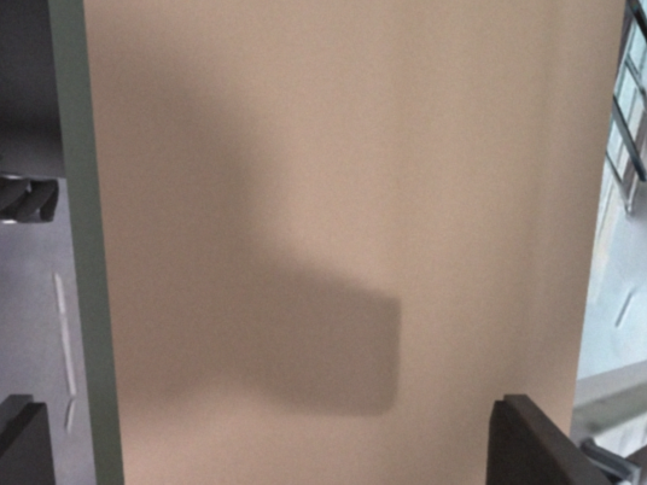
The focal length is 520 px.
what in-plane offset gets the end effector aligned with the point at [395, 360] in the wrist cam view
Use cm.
right: 3 and up: 1
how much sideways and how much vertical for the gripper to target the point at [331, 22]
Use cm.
right: 1 and up: 8
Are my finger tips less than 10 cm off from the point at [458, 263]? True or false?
True.
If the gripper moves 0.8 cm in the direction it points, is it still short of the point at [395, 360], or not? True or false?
True.
